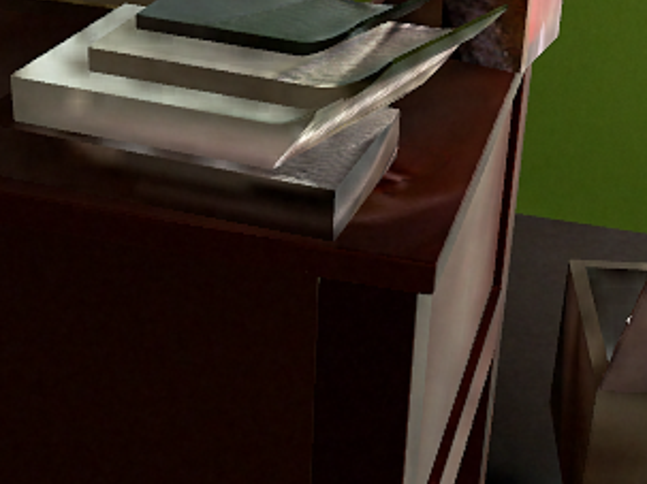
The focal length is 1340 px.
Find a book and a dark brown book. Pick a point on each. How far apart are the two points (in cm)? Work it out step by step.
Book: at (248, 69), depth ≈ 62.2 cm
Dark brown book: at (361, 158), depth ≈ 63.0 cm
Difference across the image ≈ 6.6 cm
Depth difference = 63.0 - 62.2 = 0.8 cm
Distance = √(difference across the image² + depth difference²) = √(6.6² + 0.8²) = 6.6 cm
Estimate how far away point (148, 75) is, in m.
0.632
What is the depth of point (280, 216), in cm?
61.2
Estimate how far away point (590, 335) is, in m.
1.102
